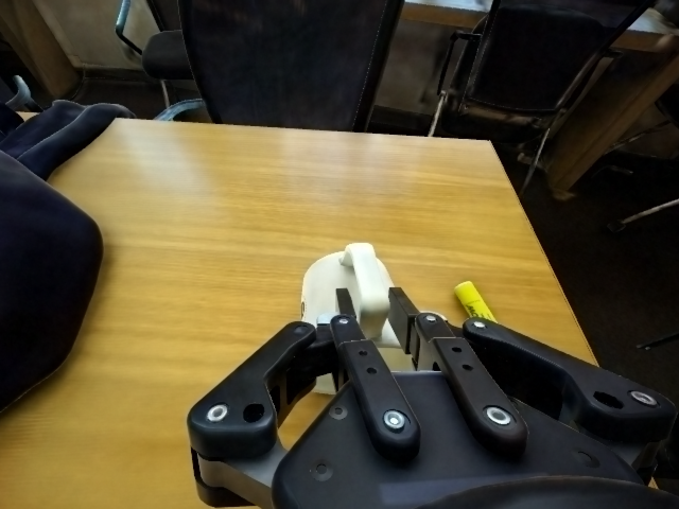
[INFO] est. distance the chair at (523, 100) to the yellow marker at (467, 299): 116.0 cm
[INFO] est. distance the spot at pixel (436, 134) to the spot at pixel (372, 280): 190.6 cm
[INFO] est. distance the spot at pixel (432, 65) to the spot at pixel (212, 258): 170.6 cm
[INFO] est. distance the spot at pixel (378, 455) to the spot at pixel (340, 366): 3.8 cm
